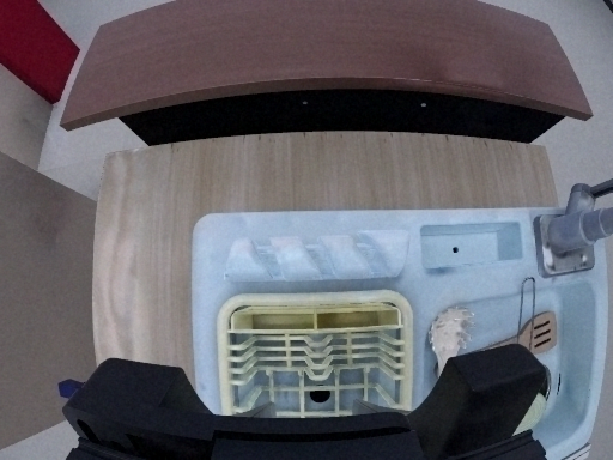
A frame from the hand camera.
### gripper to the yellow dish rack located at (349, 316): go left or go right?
Hmm, right.

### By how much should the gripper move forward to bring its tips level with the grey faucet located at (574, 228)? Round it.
Roughly 4 cm ahead of the tips.

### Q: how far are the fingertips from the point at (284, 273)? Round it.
That's about 8 cm.

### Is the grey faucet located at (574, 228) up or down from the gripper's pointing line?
It's up.

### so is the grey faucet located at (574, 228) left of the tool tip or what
no

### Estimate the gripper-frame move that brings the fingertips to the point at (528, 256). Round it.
The gripper should go 18 cm to the right, 6 cm up and 7 cm forward.

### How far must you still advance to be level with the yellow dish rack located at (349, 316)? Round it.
The yellow dish rack located at (349, 316): 9 cm.

